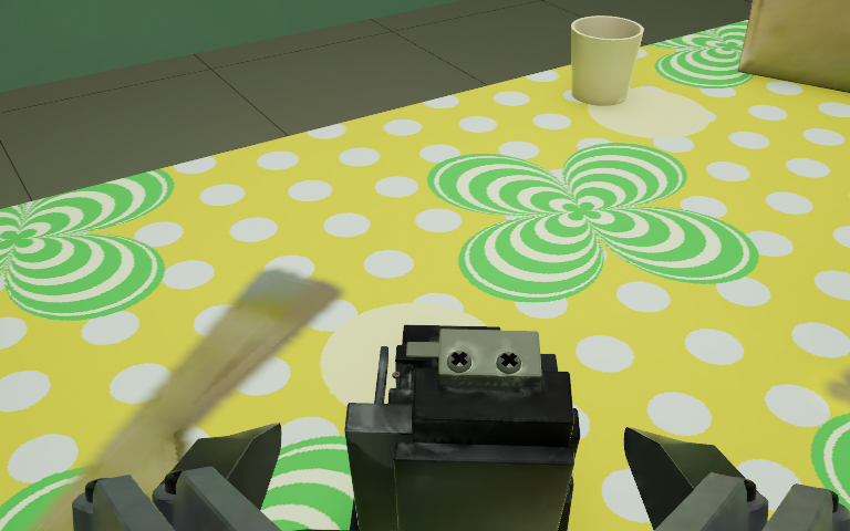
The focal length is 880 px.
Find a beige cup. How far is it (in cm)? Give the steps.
Location: (597, 58)
Edges: (607, 16), (607, 105)
Size in the image = 105 − 16 = 89 px
Physical size ≈ 6.6 cm
Distance from the camera = focal length × physical size ÷ size in the image = 880 × 6.6 ÷ 89 = 65.3 cm
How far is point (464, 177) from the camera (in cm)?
53.9
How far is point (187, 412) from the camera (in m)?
0.368
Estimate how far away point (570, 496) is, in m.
0.272
